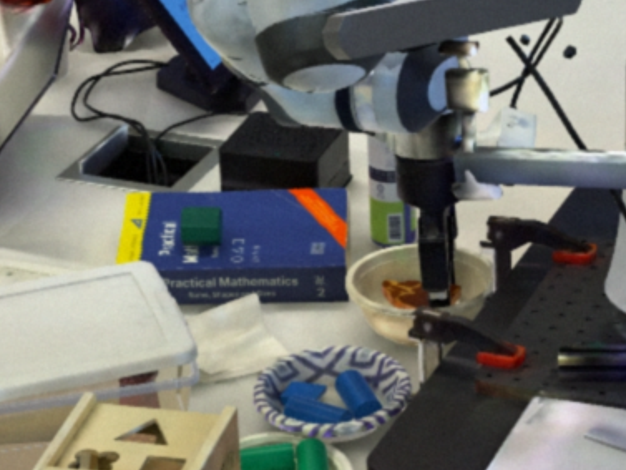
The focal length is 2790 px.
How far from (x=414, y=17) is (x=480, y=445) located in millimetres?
607

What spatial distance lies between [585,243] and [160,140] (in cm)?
80.7

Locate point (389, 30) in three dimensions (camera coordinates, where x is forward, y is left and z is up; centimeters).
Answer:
(181.1, -5.0, 13.3)

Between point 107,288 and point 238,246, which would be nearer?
point 107,288

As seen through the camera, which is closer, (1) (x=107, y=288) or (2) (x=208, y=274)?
(1) (x=107, y=288)

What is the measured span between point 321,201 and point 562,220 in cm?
37.1

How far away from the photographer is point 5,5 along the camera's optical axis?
11.167 feet

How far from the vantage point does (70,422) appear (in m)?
2.403

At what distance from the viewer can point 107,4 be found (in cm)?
352.2

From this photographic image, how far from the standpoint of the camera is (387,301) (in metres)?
2.861

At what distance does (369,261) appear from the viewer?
9.336 feet

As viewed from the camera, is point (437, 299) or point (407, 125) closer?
point (407, 125)

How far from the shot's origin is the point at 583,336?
247.1 centimetres

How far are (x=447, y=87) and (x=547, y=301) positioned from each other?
2.355 ft

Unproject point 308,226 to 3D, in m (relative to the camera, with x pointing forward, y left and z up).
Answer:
(2.956, 0.005, 0.009)

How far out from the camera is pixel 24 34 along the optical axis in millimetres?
3411

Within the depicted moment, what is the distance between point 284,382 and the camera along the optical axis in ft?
8.836

